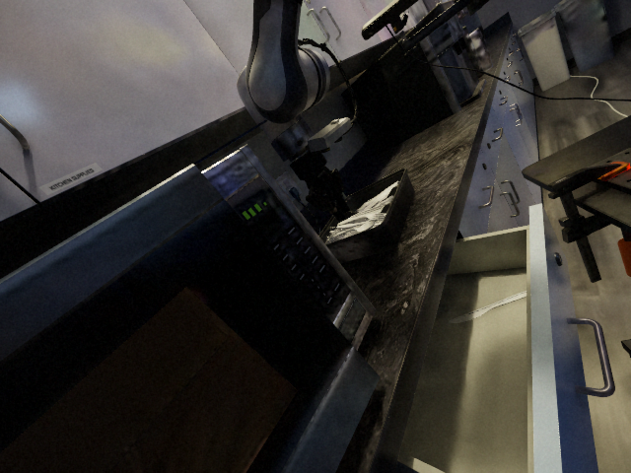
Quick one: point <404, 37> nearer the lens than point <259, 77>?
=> no
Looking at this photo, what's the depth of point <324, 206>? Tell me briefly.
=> The camera is 54.6 cm from point <324, 206>.
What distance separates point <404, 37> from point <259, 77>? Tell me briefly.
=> 57.5 cm or so.
